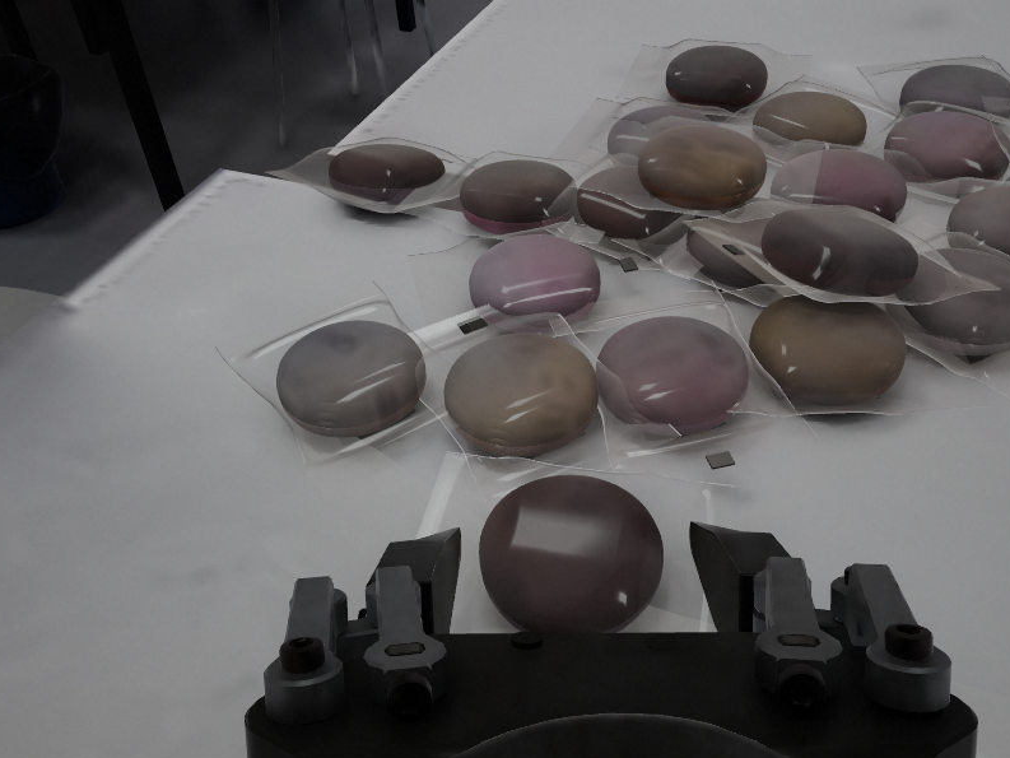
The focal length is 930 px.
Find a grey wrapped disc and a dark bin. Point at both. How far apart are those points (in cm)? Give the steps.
Grey wrapped disc: at (363, 403), depth ≈ 26.7 cm
Dark bin: at (0, 144), depth ≈ 162.4 cm
Gap in the image plane ≈ 97.2 cm
Depth gap = 162.4 - 26.7 = 135.7 cm
Distance = sqrt(gap in the image plane^2 + depth gap^2) = sqrt(97.2^2 + 135.7^2) = 166.9 cm
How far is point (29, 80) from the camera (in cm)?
173.5
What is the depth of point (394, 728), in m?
0.115
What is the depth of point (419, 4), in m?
1.823
